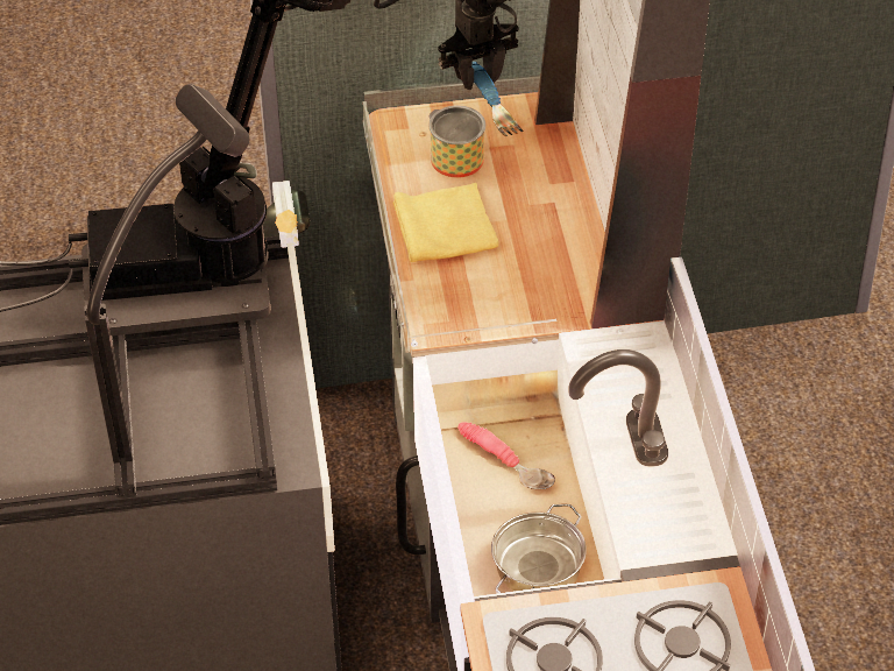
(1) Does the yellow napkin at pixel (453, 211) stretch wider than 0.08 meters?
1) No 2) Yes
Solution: 2
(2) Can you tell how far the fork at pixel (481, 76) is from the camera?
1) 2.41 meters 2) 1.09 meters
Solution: 1
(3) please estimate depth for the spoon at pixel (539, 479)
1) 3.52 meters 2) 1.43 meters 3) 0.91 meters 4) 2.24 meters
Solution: 4
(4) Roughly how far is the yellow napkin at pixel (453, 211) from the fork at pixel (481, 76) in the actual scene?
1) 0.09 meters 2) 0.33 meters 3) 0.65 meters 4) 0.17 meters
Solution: 4
